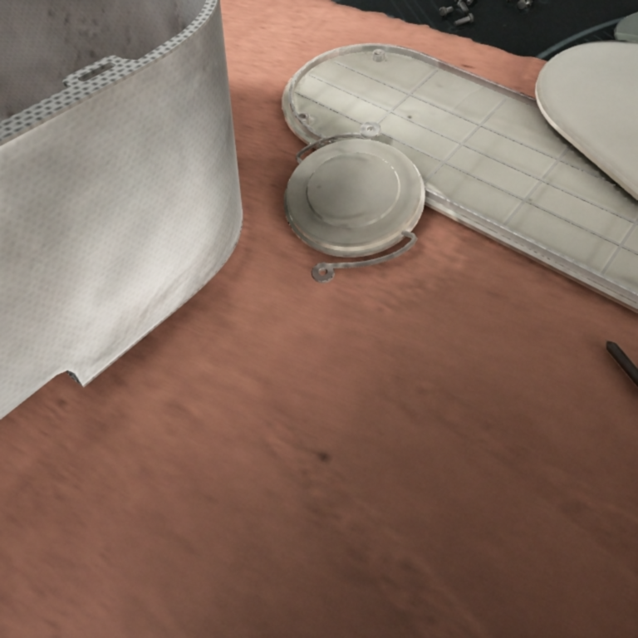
(1) What distance separates the point at 384,305 from the dark grey pointed rod at pixel 615,353? Report lengths in centimetres.
Solution: 5.3 cm
(2) Say the depth of the dark grey pointed rod at pixel 615,353. Report lengths in centimetres.
Solution: 13.7 cm
(3) The point at 179,136 closer than 5.7 cm to the lens? True or false?
Solution: False
(4) How far into the scene is the point at 507,94, counting from the camera? Report lengths in centimetres.
Solution: 18.9 cm
